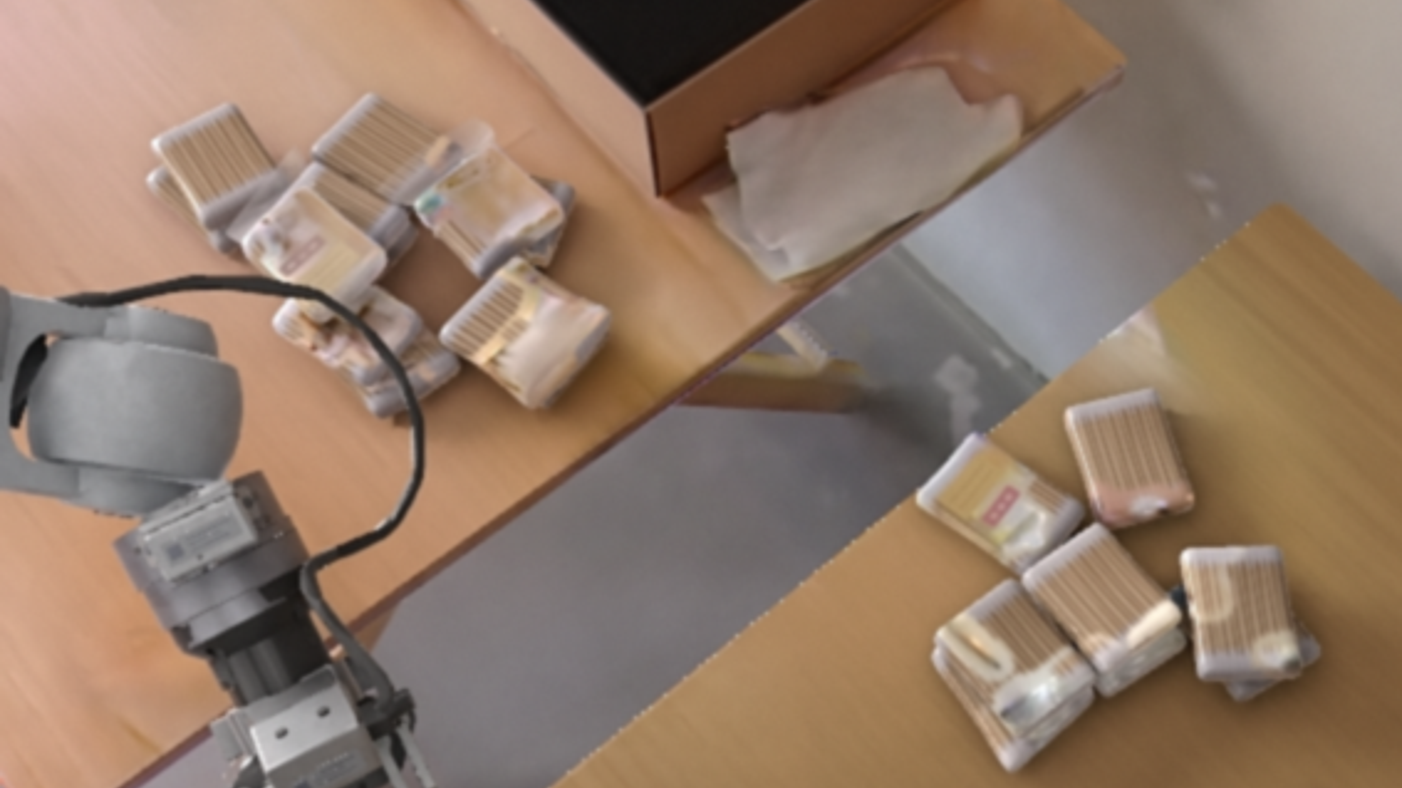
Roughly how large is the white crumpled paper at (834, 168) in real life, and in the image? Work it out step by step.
Physical size ≈ 16.5 cm
Edge pixels: (728, 230), (958, 96)
Size in the image = √((958 - 728)² + (230 - 96)²) = 266 px
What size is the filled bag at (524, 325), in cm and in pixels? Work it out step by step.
Physical size ≈ 7.2 cm
Edge pixels: (478, 291), (579, 367)
Size in the image = √((579 - 478)² + (367 - 291)²) = 126 px
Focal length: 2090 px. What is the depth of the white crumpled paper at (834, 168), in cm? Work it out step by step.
Depth = focal length × physical size / size in the image = 2090 × 16.5 / 266 = 129.6 cm
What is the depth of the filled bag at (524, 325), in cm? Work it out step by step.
Depth = focal length × physical size / size in the image = 2090 × 7.2 / 126 = 119.4 cm
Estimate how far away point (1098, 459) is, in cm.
115.0
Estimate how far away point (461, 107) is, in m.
1.268
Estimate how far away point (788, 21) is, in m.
1.207
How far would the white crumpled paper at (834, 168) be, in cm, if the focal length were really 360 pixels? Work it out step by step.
Depth = focal length × physical size / size in the image = 360 × 16.5 / 266 = 22.3 cm
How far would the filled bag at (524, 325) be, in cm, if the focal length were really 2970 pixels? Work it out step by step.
Depth = focal length × physical size / size in the image = 2970 × 7.2 / 126 = 169.7 cm
